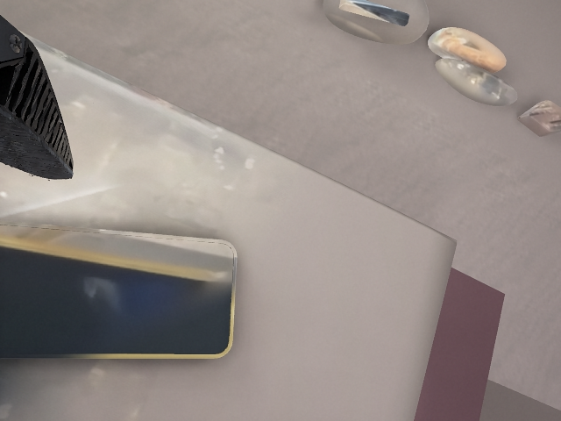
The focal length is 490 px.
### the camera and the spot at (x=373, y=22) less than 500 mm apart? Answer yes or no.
no

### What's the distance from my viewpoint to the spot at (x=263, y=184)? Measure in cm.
Depth: 34.0 cm.

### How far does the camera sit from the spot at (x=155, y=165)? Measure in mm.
Roughly 315 mm from the viewpoint.

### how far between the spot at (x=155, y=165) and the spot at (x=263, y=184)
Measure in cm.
I get 7.3 cm.

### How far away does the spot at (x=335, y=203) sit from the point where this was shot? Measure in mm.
Its depth is about 358 mm.

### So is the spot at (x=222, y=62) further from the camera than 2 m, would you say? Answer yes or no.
no

